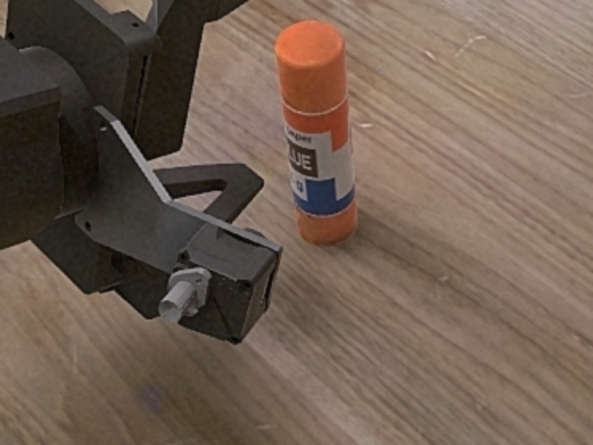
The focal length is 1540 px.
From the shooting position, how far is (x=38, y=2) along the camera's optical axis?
1.634 ft

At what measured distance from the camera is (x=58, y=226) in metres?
0.529

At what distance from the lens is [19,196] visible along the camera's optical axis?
46.8 cm

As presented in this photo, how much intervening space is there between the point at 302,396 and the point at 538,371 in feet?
0.302

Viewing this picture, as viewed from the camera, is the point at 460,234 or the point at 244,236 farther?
the point at 460,234

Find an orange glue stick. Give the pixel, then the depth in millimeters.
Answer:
[318,143], 599 millimeters

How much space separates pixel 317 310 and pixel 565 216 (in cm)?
11.4

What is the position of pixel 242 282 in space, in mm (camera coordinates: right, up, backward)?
(-16, -17, -451)

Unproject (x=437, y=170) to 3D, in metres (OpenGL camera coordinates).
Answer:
(0.062, 0.023, -0.672)

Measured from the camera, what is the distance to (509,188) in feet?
2.175

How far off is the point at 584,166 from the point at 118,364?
8.58 inches

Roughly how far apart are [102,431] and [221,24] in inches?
9.17

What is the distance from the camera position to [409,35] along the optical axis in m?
0.729

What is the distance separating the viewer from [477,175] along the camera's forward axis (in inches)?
26.33

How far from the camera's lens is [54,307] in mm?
640

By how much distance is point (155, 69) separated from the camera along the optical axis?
483mm

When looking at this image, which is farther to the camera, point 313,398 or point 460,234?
point 460,234
